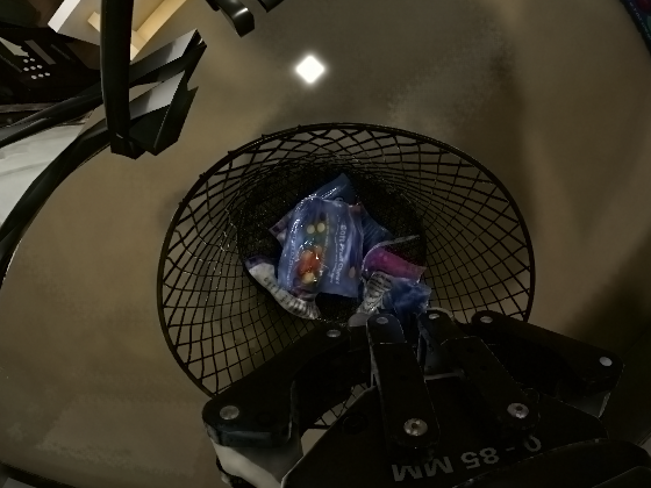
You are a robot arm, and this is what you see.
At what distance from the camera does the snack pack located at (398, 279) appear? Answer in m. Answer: 0.13 m
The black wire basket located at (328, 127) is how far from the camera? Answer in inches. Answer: 6 in
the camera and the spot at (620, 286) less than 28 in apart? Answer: Yes
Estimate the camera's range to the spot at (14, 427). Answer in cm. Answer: 33 cm
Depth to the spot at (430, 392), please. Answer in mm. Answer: 89 mm
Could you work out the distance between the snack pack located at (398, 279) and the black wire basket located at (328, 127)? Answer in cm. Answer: 7 cm
